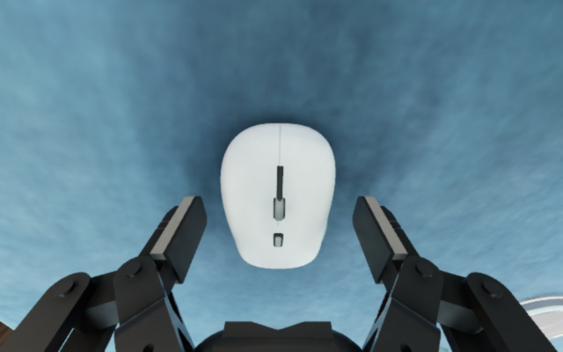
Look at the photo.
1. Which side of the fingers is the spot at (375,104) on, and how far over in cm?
Right: 4.6 centimetres.
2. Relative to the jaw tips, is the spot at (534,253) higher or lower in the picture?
Lower.
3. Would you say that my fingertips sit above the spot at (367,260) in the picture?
Yes.
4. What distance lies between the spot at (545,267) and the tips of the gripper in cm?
23.6 centimetres.
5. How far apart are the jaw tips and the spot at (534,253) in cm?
20.9 centimetres.
